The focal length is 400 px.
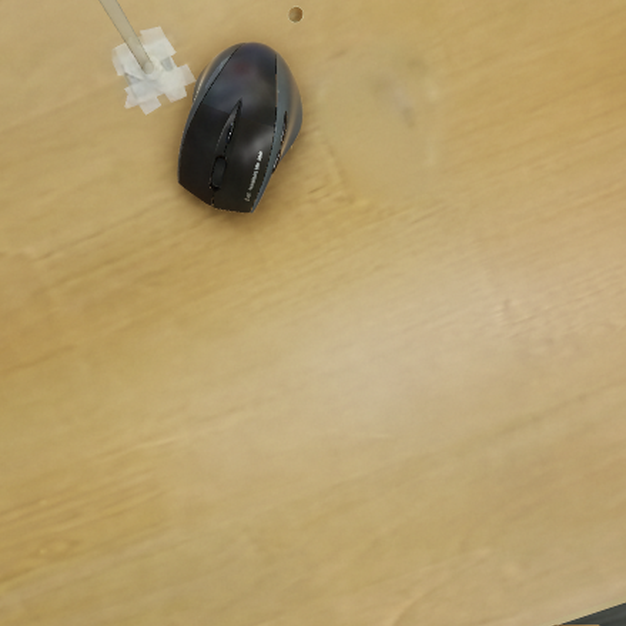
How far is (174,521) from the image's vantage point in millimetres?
282

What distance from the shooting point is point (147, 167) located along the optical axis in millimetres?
247

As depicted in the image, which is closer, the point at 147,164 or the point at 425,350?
the point at 147,164

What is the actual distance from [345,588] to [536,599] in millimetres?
130

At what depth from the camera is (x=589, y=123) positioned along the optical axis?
276 mm

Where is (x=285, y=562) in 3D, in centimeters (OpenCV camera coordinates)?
(-2.4, 17.2, 29.5)

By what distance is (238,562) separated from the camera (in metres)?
0.291

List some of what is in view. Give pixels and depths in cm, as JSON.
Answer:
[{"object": "black computer mouse", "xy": [224, 147], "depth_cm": 22.0}]

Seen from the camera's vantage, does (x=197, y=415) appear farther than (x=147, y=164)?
Yes

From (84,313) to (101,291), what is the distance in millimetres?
19

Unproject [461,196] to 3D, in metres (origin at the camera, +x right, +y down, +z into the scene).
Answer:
(0.091, -0.078, 0.274)

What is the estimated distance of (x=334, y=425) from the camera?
0.936 ft

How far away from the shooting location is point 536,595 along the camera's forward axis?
31.7cm

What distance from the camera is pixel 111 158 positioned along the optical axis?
24.3 centimetres

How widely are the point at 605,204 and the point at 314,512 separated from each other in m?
0.279

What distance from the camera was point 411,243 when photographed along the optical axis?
274 mm

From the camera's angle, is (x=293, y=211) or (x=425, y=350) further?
(x=425, y=350)

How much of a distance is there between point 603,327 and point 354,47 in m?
0.243
